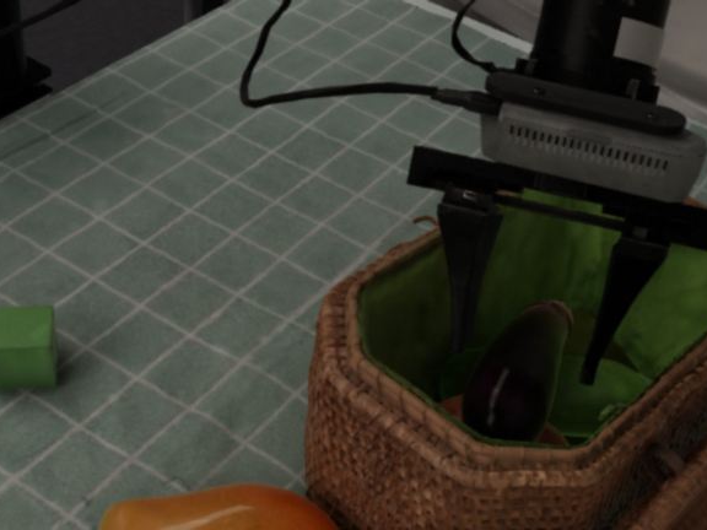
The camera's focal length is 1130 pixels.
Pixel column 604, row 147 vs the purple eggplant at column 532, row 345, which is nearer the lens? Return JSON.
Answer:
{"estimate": "pixel column 604, row 147"}
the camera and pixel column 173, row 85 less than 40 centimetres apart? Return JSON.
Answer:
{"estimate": false}
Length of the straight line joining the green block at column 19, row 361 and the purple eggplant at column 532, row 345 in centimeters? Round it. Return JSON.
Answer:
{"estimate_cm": 28}
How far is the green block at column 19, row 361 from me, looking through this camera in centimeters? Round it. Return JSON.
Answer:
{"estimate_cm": 63}
